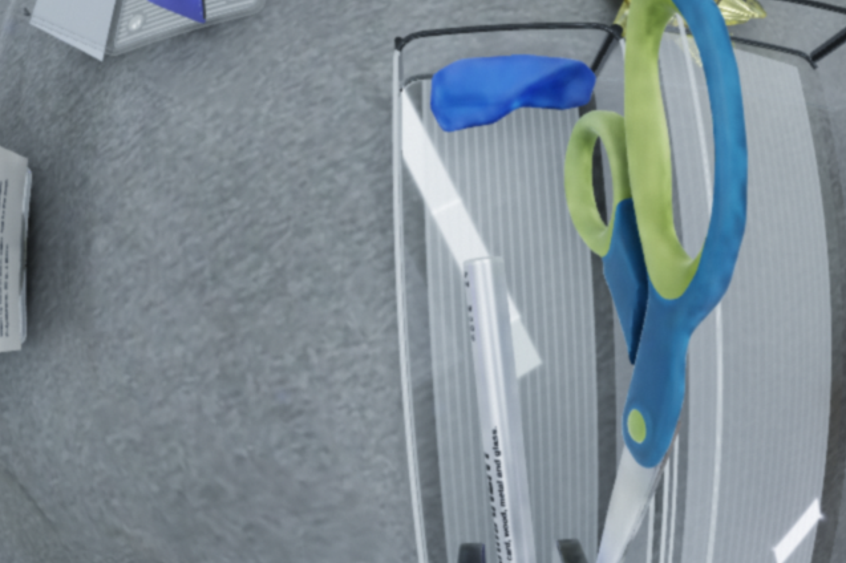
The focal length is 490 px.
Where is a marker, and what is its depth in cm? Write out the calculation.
Pixel: (509, 481)
Opposite edges: (482, 433), (521, 429)
Size in pixels = √((521 − 482)² + (433 − 429)²) = 39 px
Real size ≈ 1.2 cm
Depth = focal length × real size ÷ size in pixels = 490 × 1.2 ÷ 39 = 15.1 cm
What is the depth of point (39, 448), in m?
0.146
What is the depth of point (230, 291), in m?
0.159
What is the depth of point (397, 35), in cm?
16.6
